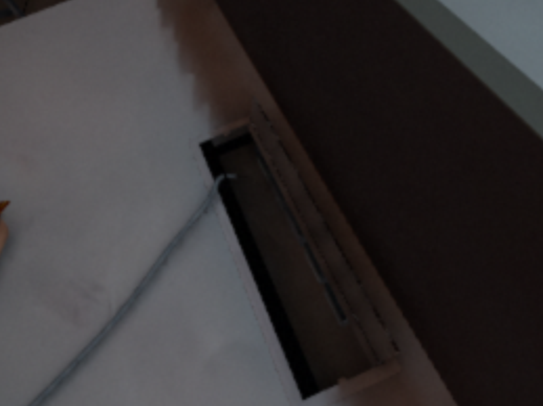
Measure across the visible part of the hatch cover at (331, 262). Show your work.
Actual size ≈ 36.3 cm
Edges: (249, 116), (386, 359)
Apparent size = √((386 − 249)² + (359 − 116)²) = 279 px
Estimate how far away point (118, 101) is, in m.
0.692
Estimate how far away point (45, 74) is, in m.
0.763
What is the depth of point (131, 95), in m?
0.695
